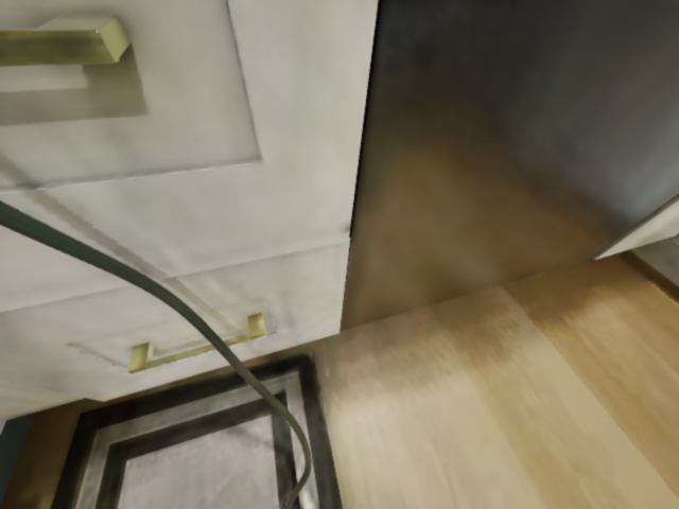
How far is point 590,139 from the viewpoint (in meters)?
0.25

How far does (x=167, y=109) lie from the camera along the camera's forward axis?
0.408 ft

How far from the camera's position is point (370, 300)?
0.39 m

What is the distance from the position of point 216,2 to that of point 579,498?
787 millimetres

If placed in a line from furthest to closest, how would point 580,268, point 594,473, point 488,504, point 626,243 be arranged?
point 580,268 > point 626,243 > point 594,473 > point 488,504

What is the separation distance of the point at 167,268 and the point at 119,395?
324 millimetres

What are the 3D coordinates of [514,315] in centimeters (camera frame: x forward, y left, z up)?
(65.1, -45.8, -16.0)

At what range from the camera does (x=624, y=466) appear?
1.534 ft

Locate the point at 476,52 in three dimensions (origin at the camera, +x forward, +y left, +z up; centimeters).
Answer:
(15.1, -8.3, 12.3)

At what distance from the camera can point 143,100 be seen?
0.389ft

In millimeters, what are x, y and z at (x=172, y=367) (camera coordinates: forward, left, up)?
(354, 238, -161)

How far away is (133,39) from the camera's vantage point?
10.3 cm

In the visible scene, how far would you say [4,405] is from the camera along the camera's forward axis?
32.1 cm

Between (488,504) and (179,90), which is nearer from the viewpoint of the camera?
(179,90)

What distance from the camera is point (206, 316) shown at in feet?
0.95

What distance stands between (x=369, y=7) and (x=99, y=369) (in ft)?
1.43

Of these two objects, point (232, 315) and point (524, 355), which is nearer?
point (232, 315)

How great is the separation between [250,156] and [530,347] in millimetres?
742

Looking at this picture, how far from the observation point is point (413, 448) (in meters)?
0.47

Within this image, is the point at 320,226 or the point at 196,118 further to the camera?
the point at 320,226

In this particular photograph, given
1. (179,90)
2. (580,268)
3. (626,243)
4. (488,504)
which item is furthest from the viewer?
(580,268)

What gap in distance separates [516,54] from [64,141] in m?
0.26

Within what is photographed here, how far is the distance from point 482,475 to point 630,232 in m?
0.57
